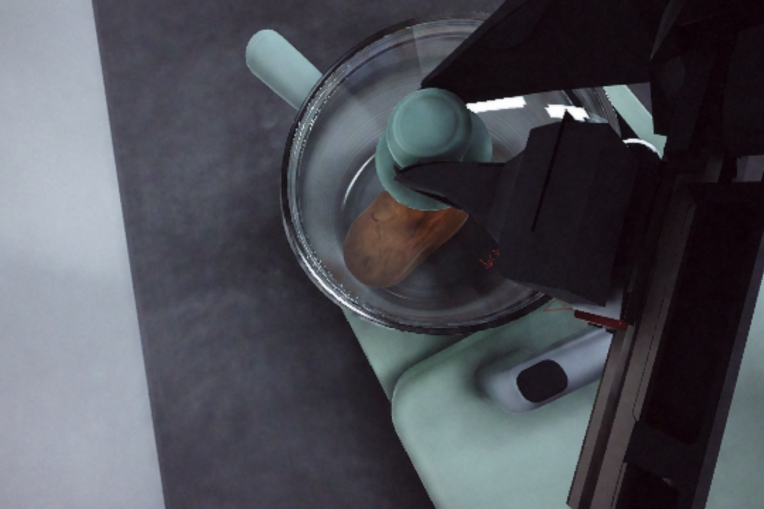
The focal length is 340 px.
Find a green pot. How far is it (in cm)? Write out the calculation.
Location: (297, 82)
Endpoints: (266, 84), (296, 49)
Apparent span = √((296 − 266)² + (84 − 49)²) = 46 px
Real span ≈ 3.1 cm
Distance = focal length × real span / apparent span = 340 × 3.1 / 46 = 22.9 cm
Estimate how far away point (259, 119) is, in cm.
36.4
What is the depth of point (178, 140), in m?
0.381
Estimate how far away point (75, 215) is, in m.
0.341
